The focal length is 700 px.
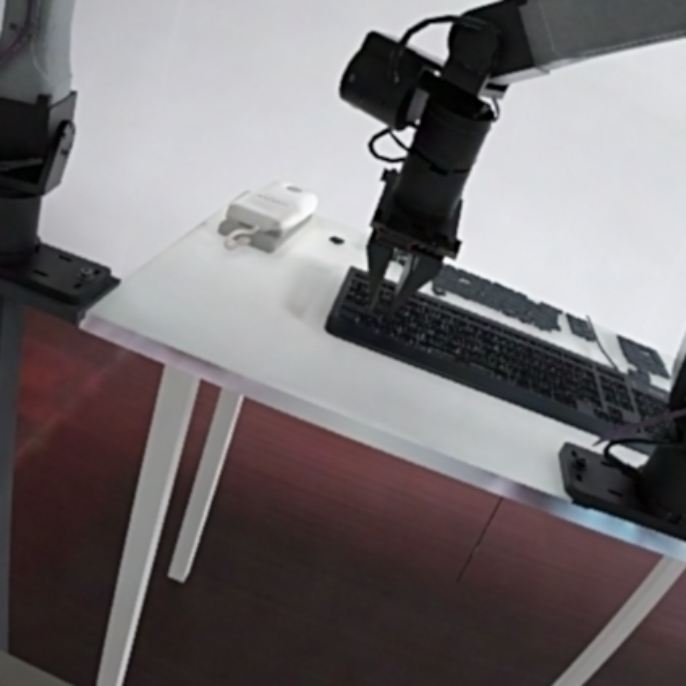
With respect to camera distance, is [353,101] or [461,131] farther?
[353,101]

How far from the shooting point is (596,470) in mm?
557

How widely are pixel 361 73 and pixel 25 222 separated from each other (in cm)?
30.7

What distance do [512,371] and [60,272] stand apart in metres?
0.44

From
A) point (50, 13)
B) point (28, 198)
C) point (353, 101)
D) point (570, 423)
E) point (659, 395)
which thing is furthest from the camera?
point (659, 395)

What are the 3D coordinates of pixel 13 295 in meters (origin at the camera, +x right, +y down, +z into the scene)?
(-0.271, -0.039, 0.528)

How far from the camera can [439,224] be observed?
1.939 ft

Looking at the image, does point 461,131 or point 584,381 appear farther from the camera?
point 584,381

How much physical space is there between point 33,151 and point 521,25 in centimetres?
39.5

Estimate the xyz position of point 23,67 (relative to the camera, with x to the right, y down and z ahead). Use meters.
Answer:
(-0.245, -0.217, 0.471)

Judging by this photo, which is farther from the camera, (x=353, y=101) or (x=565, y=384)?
(x=565, y=384)

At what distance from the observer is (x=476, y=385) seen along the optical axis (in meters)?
0.64

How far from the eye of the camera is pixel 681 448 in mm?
509

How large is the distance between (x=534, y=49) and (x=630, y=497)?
359 mm

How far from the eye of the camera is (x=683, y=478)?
1.671 ft

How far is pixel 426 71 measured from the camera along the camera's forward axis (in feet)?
1.76

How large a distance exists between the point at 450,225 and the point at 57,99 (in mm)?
348

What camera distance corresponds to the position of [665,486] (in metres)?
0.52

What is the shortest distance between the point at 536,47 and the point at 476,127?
80 mm

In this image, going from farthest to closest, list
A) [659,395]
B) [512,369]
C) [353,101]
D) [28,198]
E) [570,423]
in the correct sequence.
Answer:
[659,395] > [512,369] > [570,423] > [353,101] > [28,198]

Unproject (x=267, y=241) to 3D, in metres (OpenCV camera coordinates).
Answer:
(-0.083, -0.112, 0.760)

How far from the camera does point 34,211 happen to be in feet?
1.75

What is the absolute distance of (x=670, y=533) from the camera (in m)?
0.53
